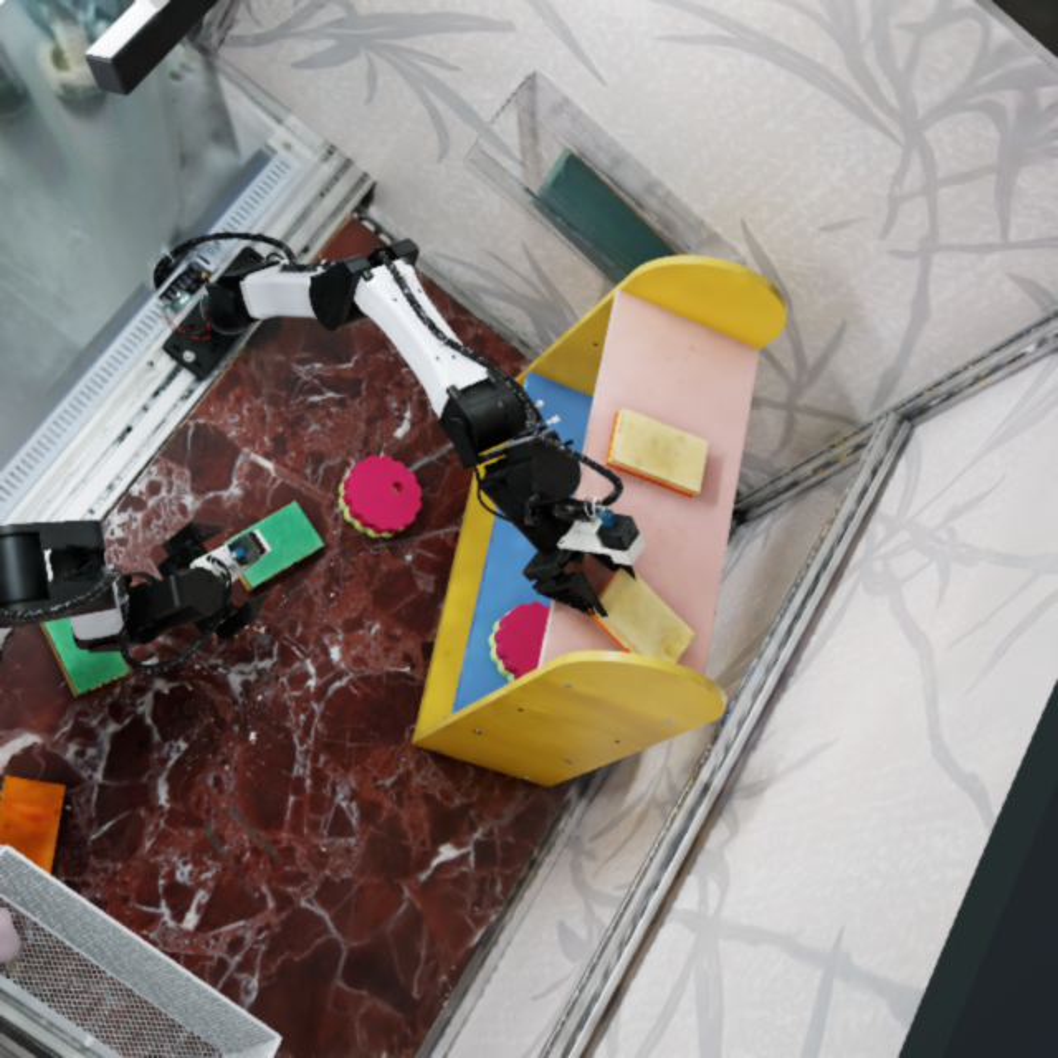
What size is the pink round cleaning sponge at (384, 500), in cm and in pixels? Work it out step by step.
Actual span ≈ 10.4 cm
Opposite edges: (352, 468), (408, 524)
Apparent span = sqrt((408 - 352)^2 + (524 - 468)^2) = 79 px
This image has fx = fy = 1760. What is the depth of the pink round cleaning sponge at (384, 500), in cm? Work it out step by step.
Depth = focal length * actual span / apparent span = 1760 * 10.4 / 79 = 231.7 cm
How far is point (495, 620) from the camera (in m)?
2.227
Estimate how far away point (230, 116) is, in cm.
245.0
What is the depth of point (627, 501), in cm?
204.7
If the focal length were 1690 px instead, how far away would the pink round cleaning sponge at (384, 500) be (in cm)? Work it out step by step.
Depth = focal length * actual span / apparent span = 1690 * 10.4 / 79 = 222.5 cm
